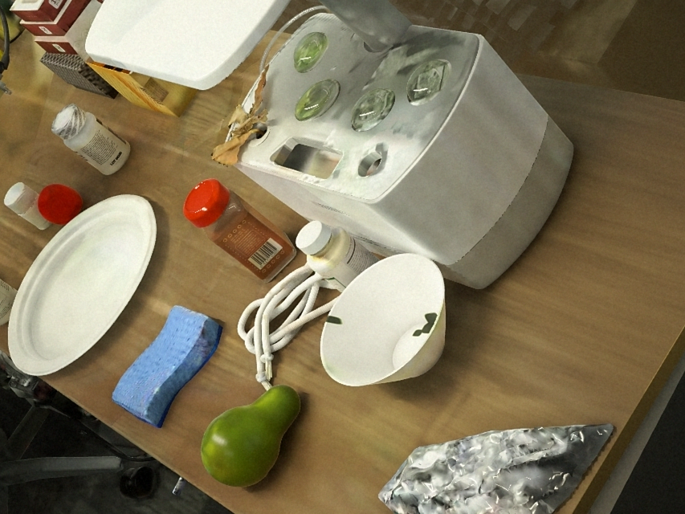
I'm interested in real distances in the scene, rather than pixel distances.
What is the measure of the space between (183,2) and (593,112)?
1.158ft

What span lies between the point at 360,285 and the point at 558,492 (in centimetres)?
27.2

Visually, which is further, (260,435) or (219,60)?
(260,435)

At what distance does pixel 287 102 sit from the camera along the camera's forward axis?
1.27 m

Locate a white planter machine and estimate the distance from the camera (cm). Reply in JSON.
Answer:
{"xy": [484, 218], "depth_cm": 116.0}

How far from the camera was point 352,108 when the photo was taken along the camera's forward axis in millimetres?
1200

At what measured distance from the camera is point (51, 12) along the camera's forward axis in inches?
68.89

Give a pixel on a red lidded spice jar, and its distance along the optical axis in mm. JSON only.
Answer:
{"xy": [235, 239], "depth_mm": 1356}

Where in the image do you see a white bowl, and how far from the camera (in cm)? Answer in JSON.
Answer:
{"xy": [393, 343], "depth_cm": 123.0}

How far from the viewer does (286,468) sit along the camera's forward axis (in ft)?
4.07

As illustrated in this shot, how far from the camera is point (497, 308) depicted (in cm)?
118.2

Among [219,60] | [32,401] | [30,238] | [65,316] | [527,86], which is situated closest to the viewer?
[219,60]

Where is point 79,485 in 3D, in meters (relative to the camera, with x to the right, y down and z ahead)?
(-0.578, 0.503, 3.305)

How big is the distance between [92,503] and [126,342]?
182.7 centimetres

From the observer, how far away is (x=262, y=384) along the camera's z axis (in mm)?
1321

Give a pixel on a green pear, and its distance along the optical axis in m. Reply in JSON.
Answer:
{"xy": [234, 441], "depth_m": 1.212}

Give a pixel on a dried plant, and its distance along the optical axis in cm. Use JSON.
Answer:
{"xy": [257, 134], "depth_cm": 127.7}

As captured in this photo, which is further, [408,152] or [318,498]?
[318,498]

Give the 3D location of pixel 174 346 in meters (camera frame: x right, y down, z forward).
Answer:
(-0.156, 0.083, 1.399)

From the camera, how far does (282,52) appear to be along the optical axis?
1.31 meters

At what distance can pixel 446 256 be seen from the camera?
1.17 metres

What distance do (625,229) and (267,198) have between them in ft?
1.45
